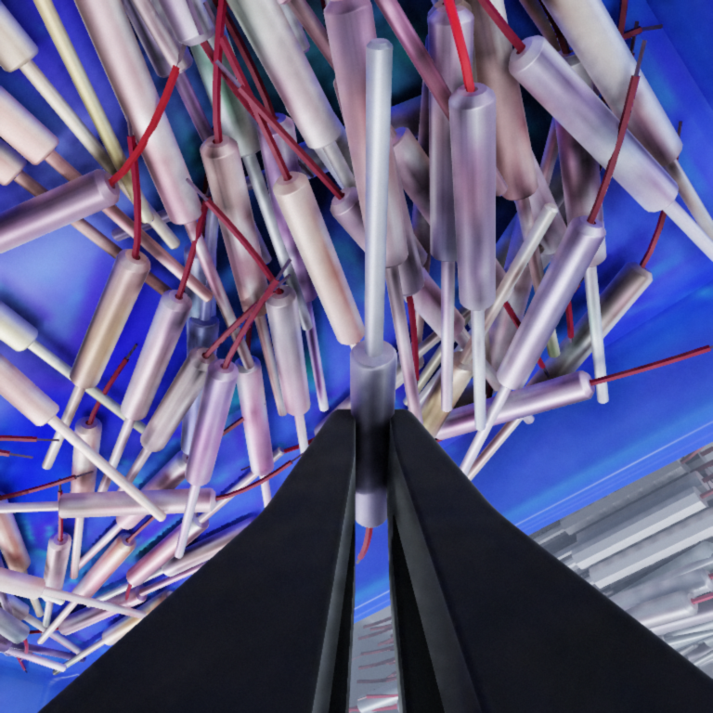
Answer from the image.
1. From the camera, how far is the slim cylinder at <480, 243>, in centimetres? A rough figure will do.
That's 9 centimetres.
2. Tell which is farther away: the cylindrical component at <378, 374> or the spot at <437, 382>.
The spot at <437, 382>, it's more distant.
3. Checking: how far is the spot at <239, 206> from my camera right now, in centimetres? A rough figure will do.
The depth is 10 centimetres.
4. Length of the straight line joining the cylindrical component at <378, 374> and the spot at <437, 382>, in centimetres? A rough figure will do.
Approximately 5 centimetres.
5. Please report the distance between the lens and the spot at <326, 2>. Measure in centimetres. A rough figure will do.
Roughly 8 centimetres.
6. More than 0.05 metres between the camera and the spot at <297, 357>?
yes
